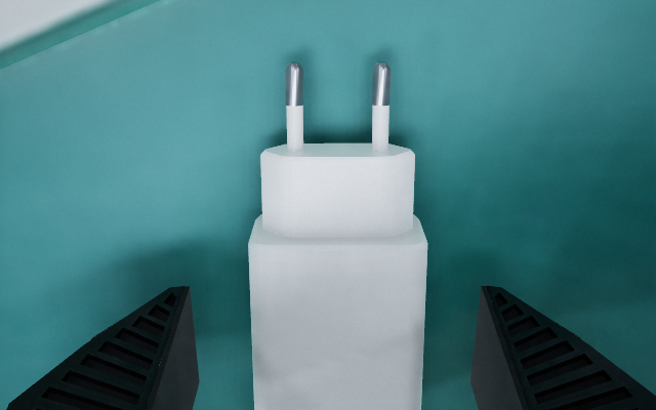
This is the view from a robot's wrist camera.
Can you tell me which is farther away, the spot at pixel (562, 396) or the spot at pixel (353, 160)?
the spot at pixel (353, 160)
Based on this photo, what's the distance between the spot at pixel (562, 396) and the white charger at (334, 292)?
5.1 cm
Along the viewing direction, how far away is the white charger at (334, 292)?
16.2 cm
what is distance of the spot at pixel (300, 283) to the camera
16.1 cm
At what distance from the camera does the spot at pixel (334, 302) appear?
16.2 cm
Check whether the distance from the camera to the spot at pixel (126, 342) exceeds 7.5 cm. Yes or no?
yes
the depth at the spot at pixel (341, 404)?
17.0 cm
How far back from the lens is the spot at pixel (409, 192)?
16.5 cm
